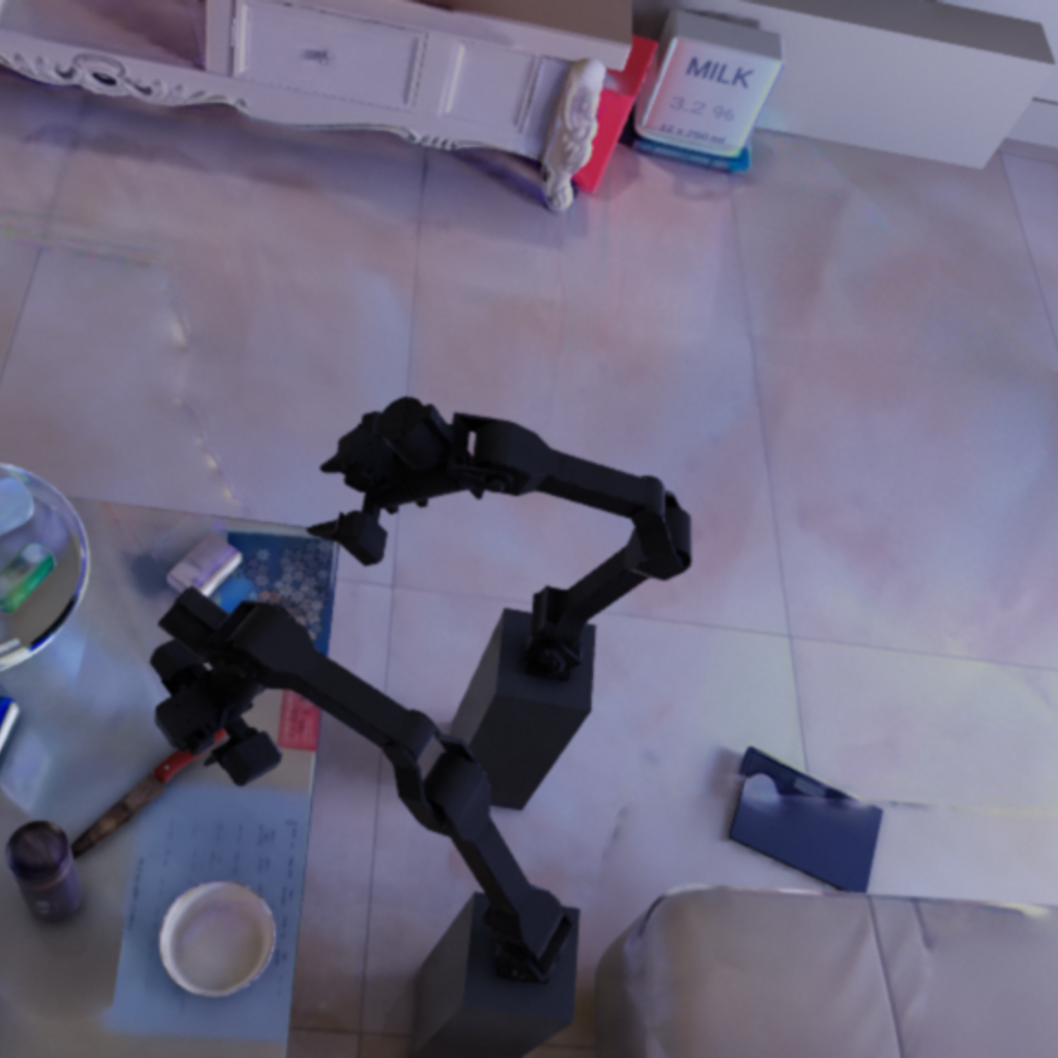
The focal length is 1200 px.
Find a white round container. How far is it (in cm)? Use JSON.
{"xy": [208, 957], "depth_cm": 140.5}
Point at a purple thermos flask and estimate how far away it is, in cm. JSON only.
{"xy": [52, 900], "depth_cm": 132.2}
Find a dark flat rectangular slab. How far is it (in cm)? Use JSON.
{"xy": [816, 842], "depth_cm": 215.0}
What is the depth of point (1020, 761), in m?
2.33
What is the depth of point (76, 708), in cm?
153.9
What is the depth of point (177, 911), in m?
1.38
